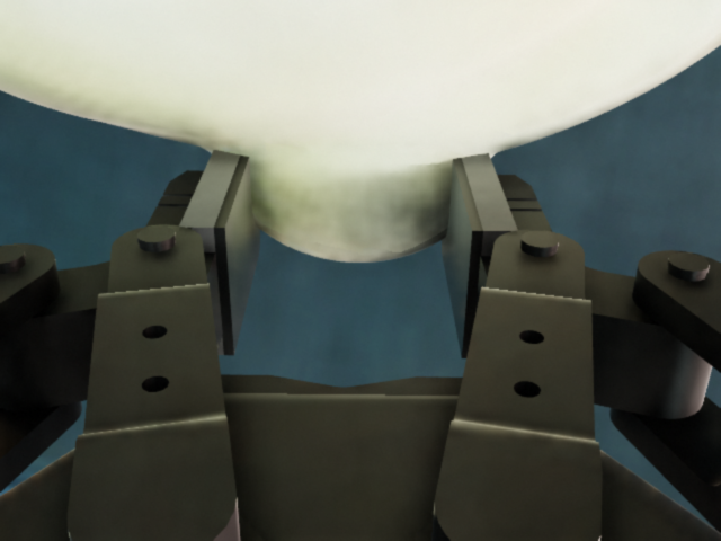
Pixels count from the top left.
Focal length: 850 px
* **camera depth of the surface at 633,494:** 75 mm
* **range the surface at 393,353 to the surface at 503,81:** 104 mm
* **deeper of the surface at 229,287 and the surface at 393,353:** The surface at 393,353
